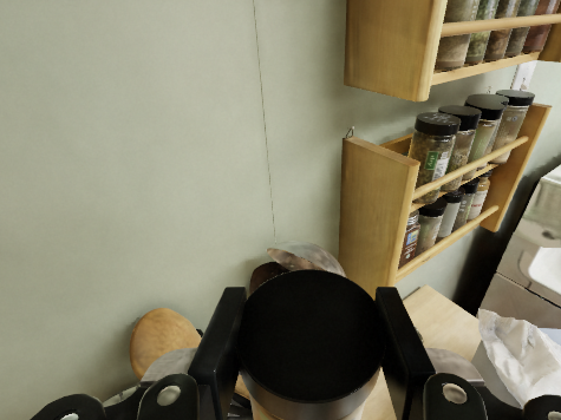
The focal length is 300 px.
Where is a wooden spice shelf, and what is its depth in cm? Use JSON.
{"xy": [367, 231], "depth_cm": 37.0}
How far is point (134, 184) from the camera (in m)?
0.235
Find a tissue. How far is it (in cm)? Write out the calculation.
Pixel: (537, 356)
Edge pixels: (501, 379), (541, 331)
Span in the image = sqrt((541 - 501)^2 + (379 - 331)^2) = 62 px
Real span ≈ 8.8 cm
Depth = focal length * real span / span in the image = 300 * 8.8 / 62 = 42.6 cm
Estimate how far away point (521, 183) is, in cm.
85.1
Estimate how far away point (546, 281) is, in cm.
70.0
